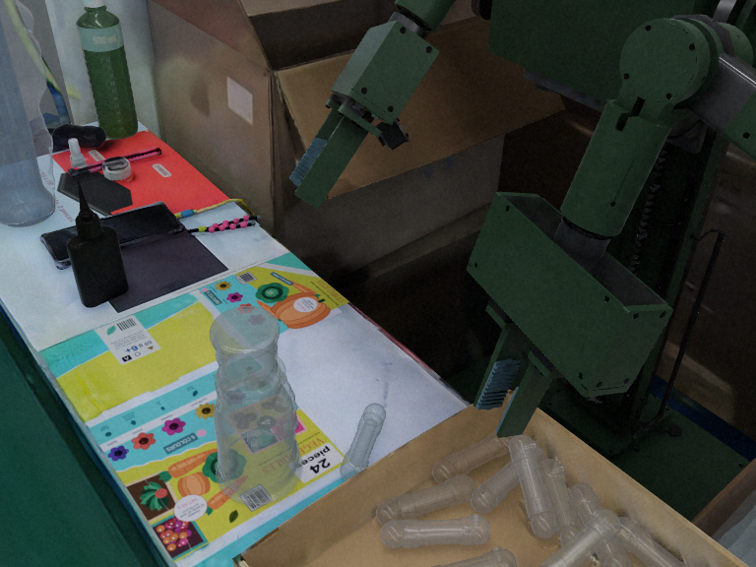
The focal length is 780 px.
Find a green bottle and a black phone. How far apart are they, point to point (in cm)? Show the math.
Green bottle: at (96, 25), depth ≈ 116.1 cm
Black phone: at (126, 222), depth ≈ 106.6 cm
Difference in the image plane ≈ 31.1 cm
Depth difference = 116.1 - 106.6 = 9.5 cm
Distance = sqrt(difference in the image plane^2 + depth difference^2) = sqrt(31.1^2 + 9.5^2) = 32.5 cm
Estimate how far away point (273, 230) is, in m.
1.22
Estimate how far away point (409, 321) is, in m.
1.48
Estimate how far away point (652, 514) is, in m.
0.68
